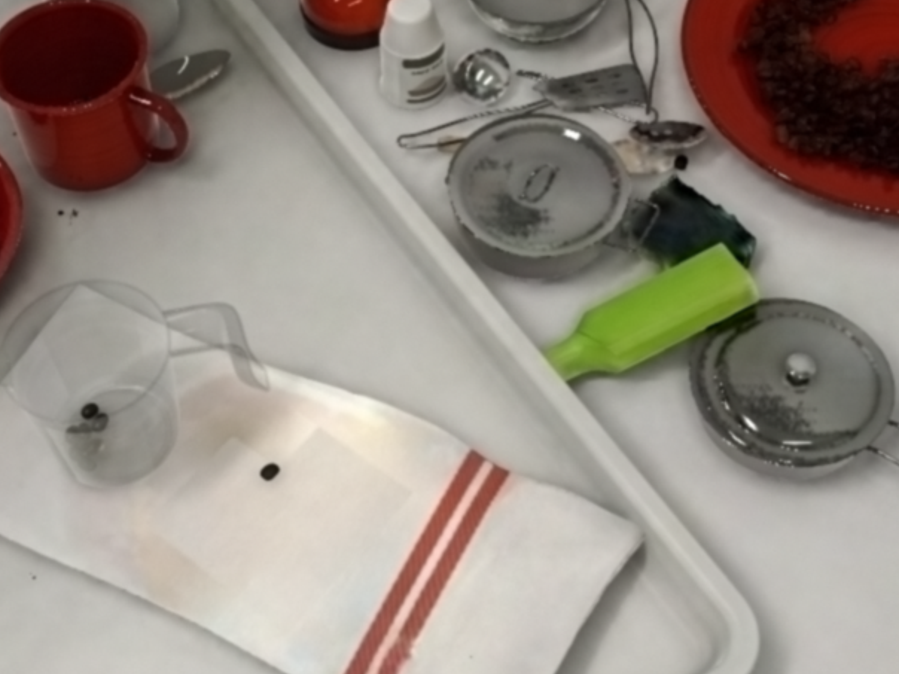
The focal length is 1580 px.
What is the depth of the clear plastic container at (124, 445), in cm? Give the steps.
Actual size: about 10.3 cm
Edges: (34, 427), (214, 302)
Size in pixels = sqrt((214 - 34)^2 + (427 - 302)^2) = 219 px
Depth = focal length * actual size / size in pixels = 1580 * 10.3 / 219 = 74.3 cm
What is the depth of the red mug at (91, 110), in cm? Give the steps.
Actual size: about 11.3 cm
Edges: (43, 3), (123, 182)
Size in pixels = sqrt((123 - 43)^2 + (182 - 3)^2) = 196 px
Depth = focal length * actual size / size in pixels = 1580 * 11.3 / 196 = 91.1 cm
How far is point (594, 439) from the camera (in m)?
0.781
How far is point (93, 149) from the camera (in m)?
0.893
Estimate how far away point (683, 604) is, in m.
0.748
